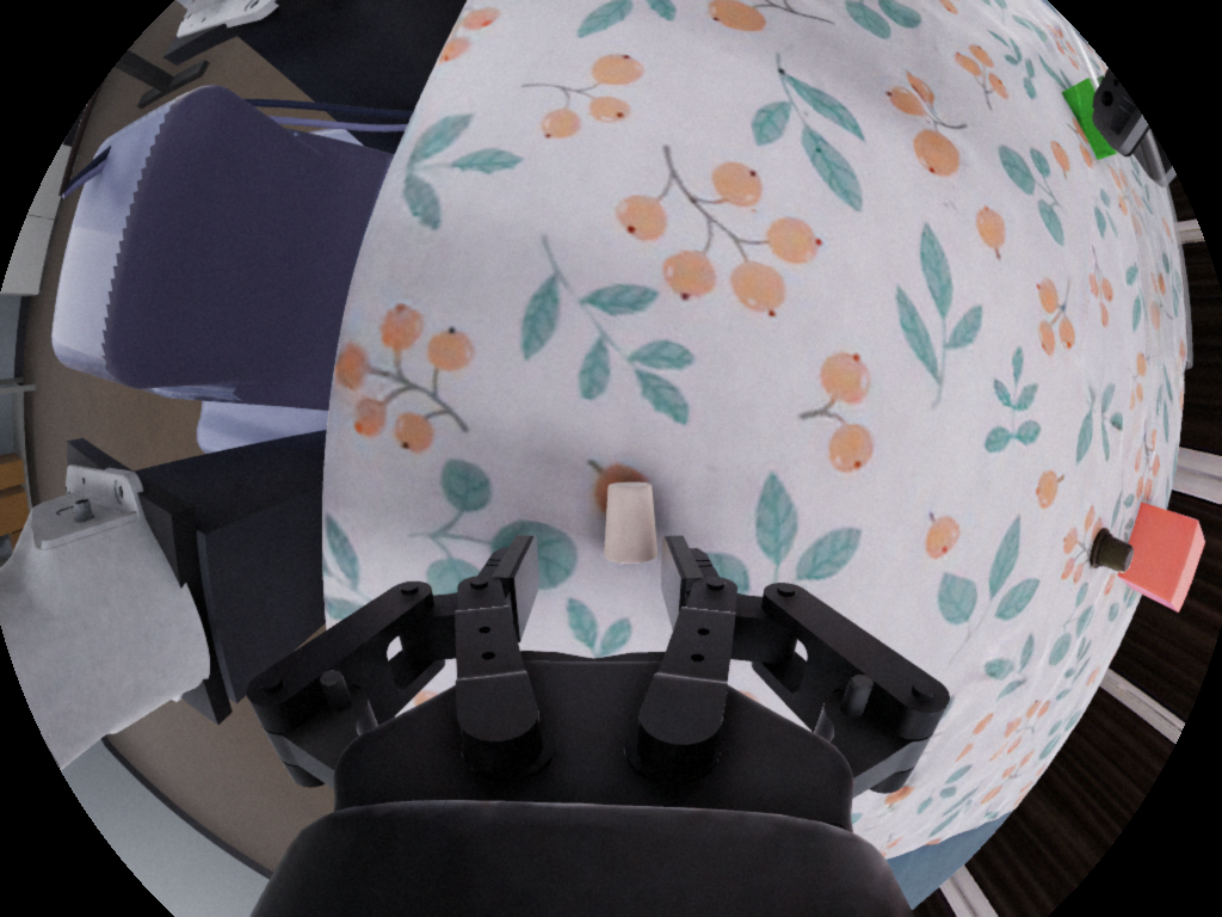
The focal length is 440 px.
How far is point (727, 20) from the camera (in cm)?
13.2
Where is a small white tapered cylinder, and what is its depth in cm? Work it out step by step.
Pixel: (637, 514)
Endpoints: (630, 482), (630, 563)
Size in the image = 563 - 482 = 81 px
Real size ≈ 2.9 cm
Distance = focal length × real size / size in the image = 440 × 2.9 / 81 = 15.8 cm
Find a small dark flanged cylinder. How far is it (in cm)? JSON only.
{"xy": [1094, 561], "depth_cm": 17.3}
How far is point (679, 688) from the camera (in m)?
0.06
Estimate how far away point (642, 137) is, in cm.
14.6
